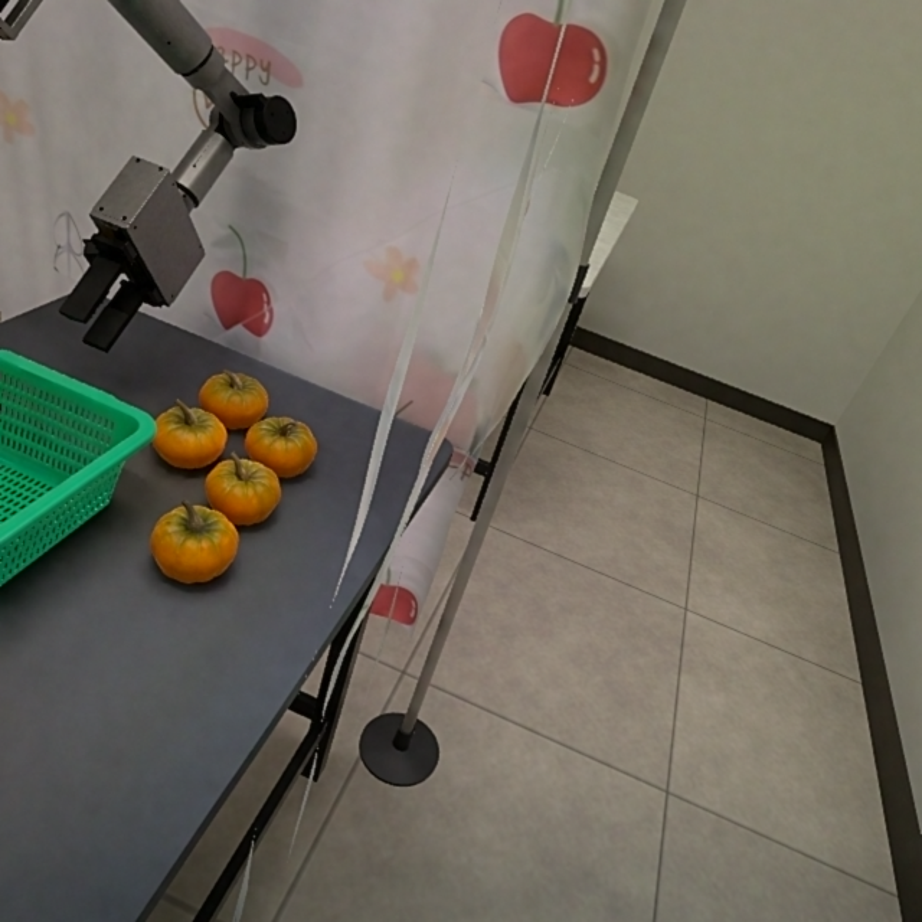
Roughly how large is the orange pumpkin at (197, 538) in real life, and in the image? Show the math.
Real size: about 7.6 cm
Edge pixels: (164, 572), (222, 514)
Size in pixels = sqrt((222 - 164)^2 + (572 - 514)^2) = 82 px
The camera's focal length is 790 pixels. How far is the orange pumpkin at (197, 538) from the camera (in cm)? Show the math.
Distance = focal length * real size / size in pixels = 790 * 7.6 / 82 = 73.2 cm
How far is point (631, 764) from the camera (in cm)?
166.4
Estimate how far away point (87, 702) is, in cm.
63.5
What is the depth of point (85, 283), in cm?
79.8
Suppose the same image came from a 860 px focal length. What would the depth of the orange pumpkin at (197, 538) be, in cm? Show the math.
Distance = focal length * real size / size in pixels = 860 * 7.6 / 82 = 79.7 cm
